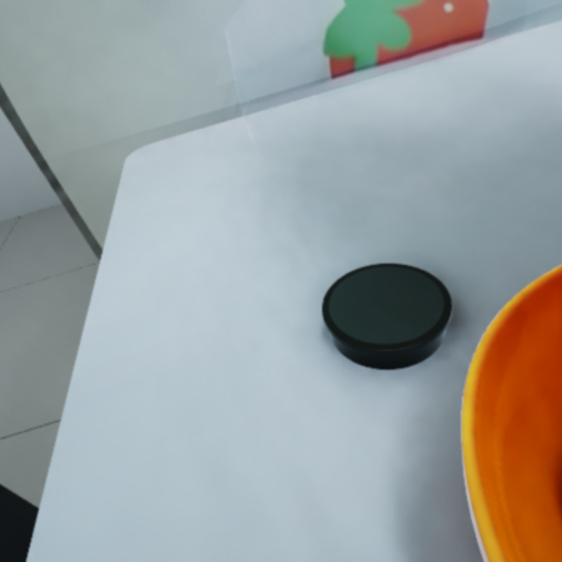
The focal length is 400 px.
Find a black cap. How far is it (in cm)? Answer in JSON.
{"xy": [379, 295], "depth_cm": 15.0}
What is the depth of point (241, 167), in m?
0.298
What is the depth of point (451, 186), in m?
0.218
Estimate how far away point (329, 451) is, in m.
0.122
